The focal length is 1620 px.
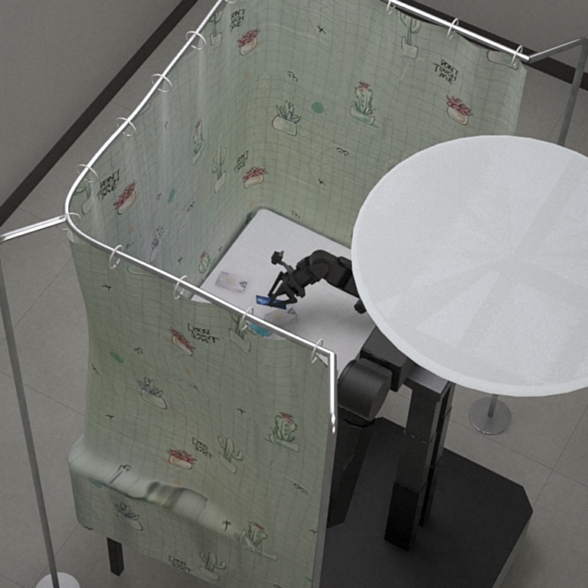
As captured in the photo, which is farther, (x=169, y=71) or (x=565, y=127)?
(x=565, y=127)

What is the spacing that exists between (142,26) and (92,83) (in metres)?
0.34

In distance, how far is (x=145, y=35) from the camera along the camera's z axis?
6131 millimetres

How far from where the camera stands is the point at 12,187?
5.68 meters

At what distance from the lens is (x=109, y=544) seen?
188.57 inches

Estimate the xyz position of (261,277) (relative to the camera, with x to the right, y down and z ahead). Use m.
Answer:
(-0.095, -0.048, 4.703)

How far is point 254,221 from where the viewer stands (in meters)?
4.82

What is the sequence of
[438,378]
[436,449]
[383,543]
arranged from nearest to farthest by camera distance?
[438,378], [436,449], [383,543]

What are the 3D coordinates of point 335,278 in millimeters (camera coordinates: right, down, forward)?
(115, -43, 4446)

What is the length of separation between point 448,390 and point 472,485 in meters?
0.78

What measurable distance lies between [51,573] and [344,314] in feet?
3.79

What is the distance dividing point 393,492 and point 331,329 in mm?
492

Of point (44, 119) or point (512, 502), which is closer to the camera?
point (512, 502)

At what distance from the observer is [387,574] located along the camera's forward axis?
4710 mm

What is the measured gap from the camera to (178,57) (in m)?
3.81

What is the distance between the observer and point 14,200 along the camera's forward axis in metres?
5.72

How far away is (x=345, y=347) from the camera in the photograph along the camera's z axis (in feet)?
14.99
